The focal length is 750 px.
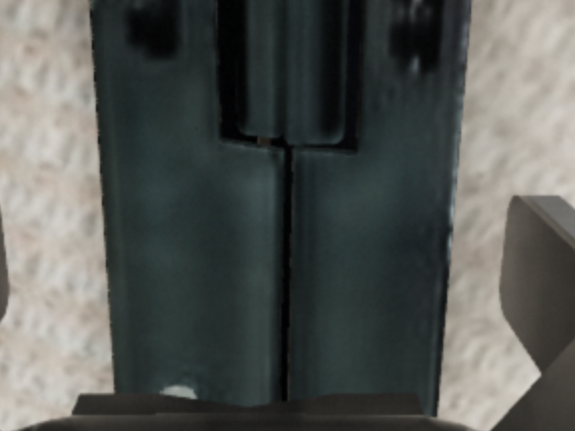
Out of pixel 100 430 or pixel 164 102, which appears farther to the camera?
pixel 164 102

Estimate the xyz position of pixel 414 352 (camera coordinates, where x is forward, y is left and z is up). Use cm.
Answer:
(14.1, -2.4, -2.5)

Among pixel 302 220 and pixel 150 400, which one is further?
pixel 302 220

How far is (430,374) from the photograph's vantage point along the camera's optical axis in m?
0.143

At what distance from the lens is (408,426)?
6.3 centimetres

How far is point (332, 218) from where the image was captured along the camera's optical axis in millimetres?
132

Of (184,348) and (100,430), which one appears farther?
(184,348)

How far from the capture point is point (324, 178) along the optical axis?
0.424 ft

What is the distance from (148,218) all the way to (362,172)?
3.8 cm

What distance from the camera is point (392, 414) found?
0.067m

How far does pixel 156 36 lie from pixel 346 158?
0.038 m

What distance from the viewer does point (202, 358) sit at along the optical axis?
0.461ft

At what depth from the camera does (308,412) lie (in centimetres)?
6.7

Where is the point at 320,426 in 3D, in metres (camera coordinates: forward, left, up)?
(0.063, -0.003, -0.018)

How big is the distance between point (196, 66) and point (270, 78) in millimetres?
13

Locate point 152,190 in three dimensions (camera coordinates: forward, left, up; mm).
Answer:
(129, 23, 4)

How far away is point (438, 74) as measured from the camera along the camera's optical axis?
0.124 meters

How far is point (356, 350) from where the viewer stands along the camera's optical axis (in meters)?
0.141

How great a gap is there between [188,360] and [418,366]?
0.141 ft

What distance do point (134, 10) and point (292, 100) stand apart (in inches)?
1.17

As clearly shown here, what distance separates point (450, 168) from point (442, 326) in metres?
0.030
